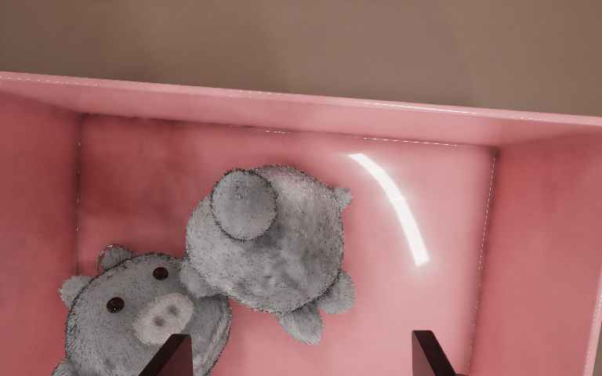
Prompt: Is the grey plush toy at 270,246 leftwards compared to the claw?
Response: Yes

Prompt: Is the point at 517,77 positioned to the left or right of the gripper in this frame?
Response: My answer: right.

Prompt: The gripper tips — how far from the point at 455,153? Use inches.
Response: roughly 6.7 in

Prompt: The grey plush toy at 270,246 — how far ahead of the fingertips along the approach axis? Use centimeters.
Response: 3.3 cm along the approach axis.

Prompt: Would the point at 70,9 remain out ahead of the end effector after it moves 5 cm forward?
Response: Yes

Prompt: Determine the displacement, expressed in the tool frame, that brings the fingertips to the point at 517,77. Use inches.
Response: The TCP reaches the point at 517,77 after a tool-frame translation of 5.5 in to the right, 5.2 in up and 4.6 in forward.

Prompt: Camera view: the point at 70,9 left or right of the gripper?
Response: Easy: left.

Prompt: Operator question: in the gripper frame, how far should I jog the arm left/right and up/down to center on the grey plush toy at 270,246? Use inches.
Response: Go 0.7 in to the left and 1.3 in up.

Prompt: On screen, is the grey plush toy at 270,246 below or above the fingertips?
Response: In the photo, the grey plush toy at 270,246 is above the fingertips.

